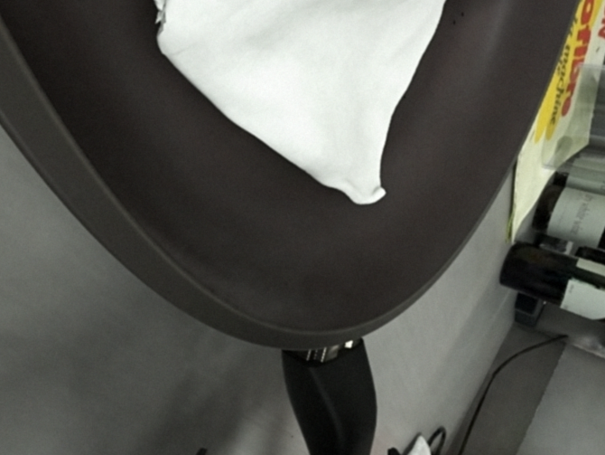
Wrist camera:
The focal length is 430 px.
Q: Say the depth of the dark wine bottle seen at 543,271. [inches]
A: 23.3 inches.
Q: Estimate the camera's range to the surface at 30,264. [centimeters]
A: 12.0 centimeters.
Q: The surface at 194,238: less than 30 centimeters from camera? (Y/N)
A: Y.
